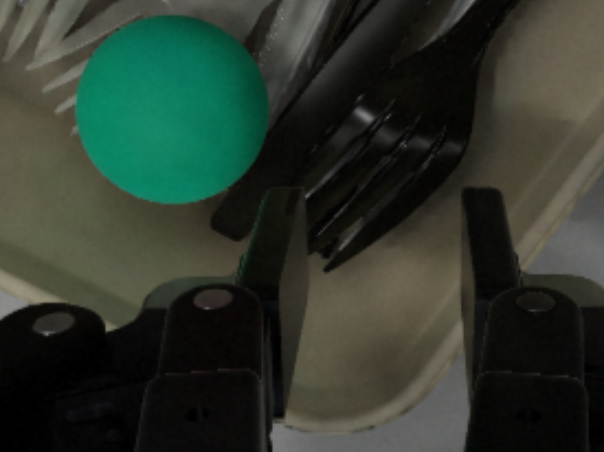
> What's the depth to the black plastic fork at [396, 108]? Write numbers in words.
two hundred eighteen millimetres
> How far into the scene is the green ball at [157, 137], counting from the camera? Write numbers in words.
two hundred four millimetres
> how far away is the spot at pixel [233, 178] from the camera in this shot
Write numbers in words.
two hundred nineteen millimetres
> What depth would a depth sensor at the camera report for the spot at pixel [71, 347]? Write numbers in words.
one hundred twenty-five millimetres
> Quick sanity check: the spot at pixel [148, 80] more than 420 millimetres out from the camera?
no
> Looking at this photo, what's the depth of the spot at pixel [269, 75]? Write numbers in words.
two hundred thirty-four millimetres
> Can you tell how far the spot at pixel [157, 141] is from the camera? Write numbers in words.
two hundred four millimetres
